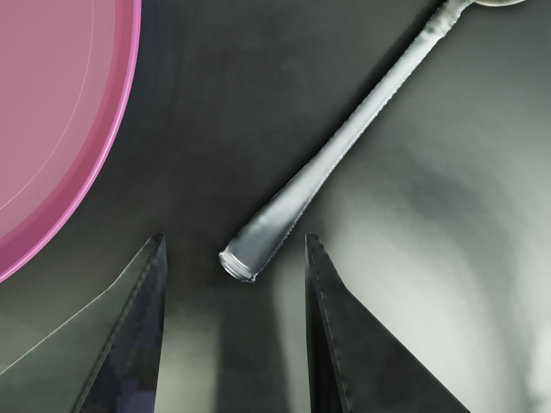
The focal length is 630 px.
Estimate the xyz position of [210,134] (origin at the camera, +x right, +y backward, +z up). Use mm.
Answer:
(-19, -187, 21)

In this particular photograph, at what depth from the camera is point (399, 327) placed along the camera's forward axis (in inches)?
7.72

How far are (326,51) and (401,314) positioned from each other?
0.273 feet

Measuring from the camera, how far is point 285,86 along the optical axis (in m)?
0.185

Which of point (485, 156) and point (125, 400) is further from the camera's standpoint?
point (485, 156)

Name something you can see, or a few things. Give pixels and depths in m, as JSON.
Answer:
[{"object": "metal spoon", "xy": [244, 249], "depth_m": 0.190}]

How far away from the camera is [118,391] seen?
0.408 ft

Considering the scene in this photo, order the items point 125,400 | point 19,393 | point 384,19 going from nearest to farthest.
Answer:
point 19,393
point 125,400
point 384,19

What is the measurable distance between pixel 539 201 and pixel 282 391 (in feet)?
0.322

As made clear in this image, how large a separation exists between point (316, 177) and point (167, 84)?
0.051 metres

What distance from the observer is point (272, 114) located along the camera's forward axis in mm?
186

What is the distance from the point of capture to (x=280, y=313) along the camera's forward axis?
196 millimetres

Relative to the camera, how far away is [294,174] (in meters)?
0.189

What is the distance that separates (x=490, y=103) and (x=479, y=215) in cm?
3.3

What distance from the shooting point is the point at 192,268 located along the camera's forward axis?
19.4 cm

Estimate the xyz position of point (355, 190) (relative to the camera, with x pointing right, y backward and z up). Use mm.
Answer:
(24, -189, 5)

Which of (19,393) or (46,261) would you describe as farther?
(46,261)

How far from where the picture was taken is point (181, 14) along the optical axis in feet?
0.596
